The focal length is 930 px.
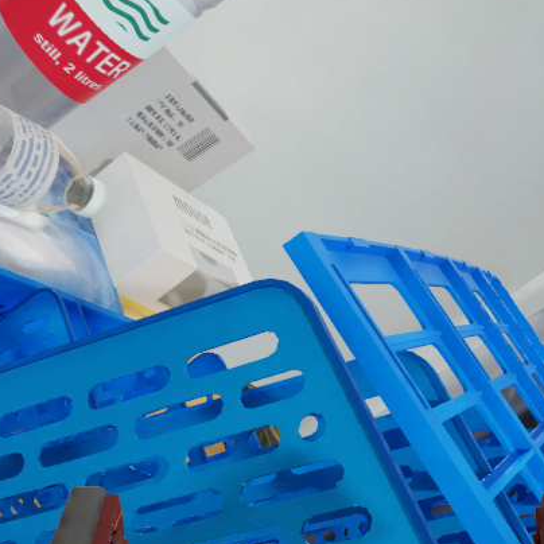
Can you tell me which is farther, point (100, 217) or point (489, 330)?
point (100, 217)

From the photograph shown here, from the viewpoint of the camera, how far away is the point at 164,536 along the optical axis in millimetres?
215

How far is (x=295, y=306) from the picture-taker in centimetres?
21.7

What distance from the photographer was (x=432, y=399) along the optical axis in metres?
0.274

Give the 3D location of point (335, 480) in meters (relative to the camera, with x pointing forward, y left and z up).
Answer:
(0.281, -0.020, -0.063)

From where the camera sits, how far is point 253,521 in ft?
0.671

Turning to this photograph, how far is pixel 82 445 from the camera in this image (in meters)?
0.334

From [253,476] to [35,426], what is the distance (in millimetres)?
272

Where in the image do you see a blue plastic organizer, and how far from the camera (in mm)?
[414,272], 309 mm

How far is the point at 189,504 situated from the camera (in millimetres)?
304

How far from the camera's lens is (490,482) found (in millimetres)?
251

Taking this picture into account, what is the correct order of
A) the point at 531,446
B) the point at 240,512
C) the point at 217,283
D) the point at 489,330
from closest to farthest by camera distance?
the point at 240,512 → the point at 531,446 → the point at 489,330 → the point at 217,283

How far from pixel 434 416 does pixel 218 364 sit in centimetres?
37.1

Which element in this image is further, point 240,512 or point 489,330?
point 489,330

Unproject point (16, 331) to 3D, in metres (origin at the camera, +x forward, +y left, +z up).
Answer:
(0.482, 0.131, -0.031)

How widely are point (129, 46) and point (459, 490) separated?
1.617 ft

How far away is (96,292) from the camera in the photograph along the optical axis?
66.5 centimetres

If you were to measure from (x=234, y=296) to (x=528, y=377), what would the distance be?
0.186 metres
